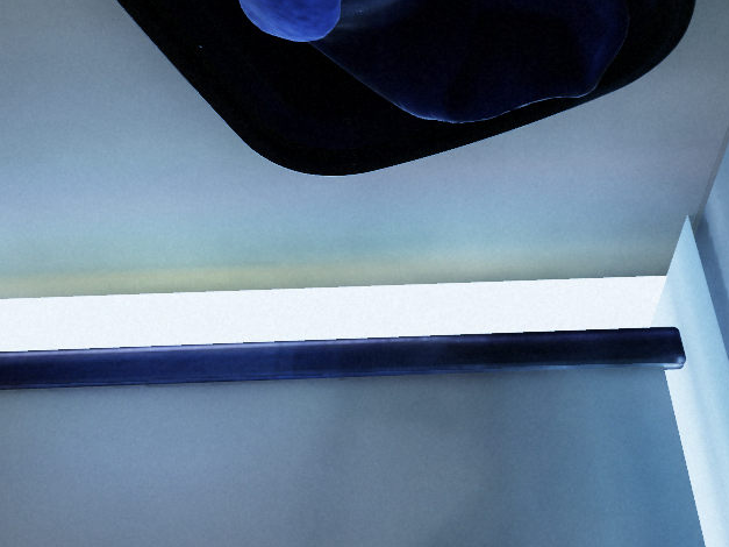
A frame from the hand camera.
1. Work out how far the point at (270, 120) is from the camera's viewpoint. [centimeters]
33
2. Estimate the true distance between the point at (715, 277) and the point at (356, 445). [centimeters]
17
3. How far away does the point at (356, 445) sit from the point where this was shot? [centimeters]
44
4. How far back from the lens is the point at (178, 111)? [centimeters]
38
